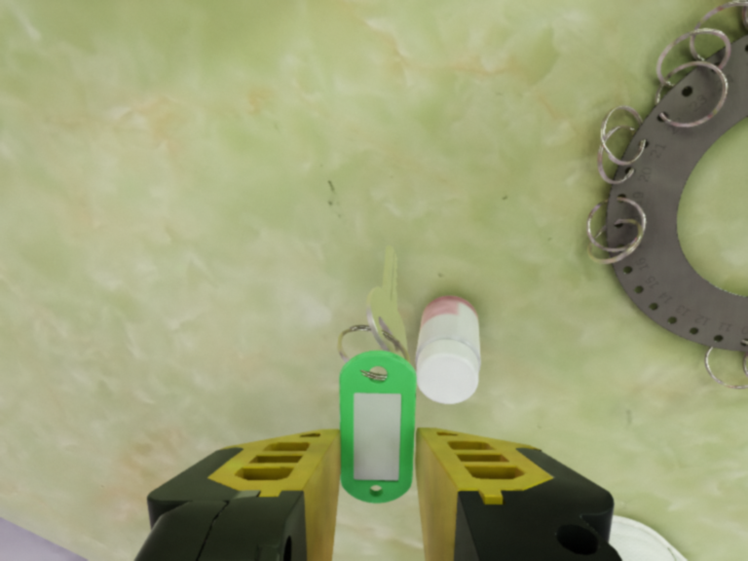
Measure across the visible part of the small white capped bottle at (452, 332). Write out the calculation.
Physical size ≈ 2.7 cm
Opposite edges: (419, 329), (479, 335)
Size in the image = √((479 − 419)² + (335 − 329)²) = 60 px
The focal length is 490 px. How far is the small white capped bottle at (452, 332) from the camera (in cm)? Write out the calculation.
Depth = focal length × physical size ÷ size in the image = 490 × 2.7 ÷ 60 = 22.1 cm
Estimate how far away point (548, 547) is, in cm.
6.9
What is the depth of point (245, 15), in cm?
20.2
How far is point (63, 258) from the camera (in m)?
0.270
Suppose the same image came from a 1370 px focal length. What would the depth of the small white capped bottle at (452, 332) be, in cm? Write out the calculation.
Depth = focal length × physical size ÷ size in the image = 1370 × 2.7 ÷ 60 = 61.7 cm
